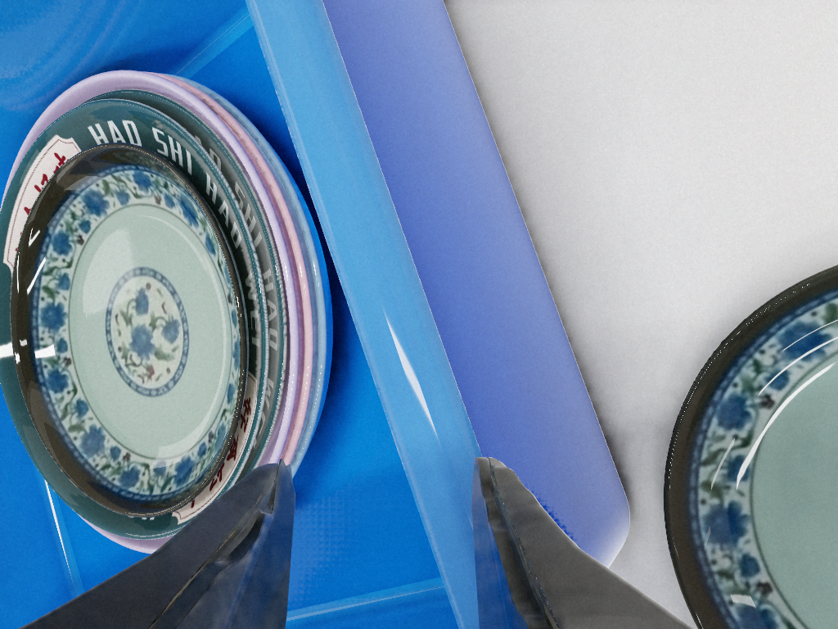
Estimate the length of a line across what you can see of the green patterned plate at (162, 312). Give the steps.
Real size ~ 15.1 cm
Opposite edges: (129, 143), (129, 516)
Size in pixels = 516 - 143 = 373 px
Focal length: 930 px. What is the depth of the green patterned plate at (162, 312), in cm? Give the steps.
Distance = focal length * real size / size in pixels = 930 * 15.1 / 373 = 37.6 cm
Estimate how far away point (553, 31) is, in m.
0.307
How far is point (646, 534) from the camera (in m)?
0.305
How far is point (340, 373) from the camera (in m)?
0.371
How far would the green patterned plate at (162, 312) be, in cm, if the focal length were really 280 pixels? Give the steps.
Distance = focal length * real size / size in pixels = 280 * 15.1 / 373 = 11.3 cm
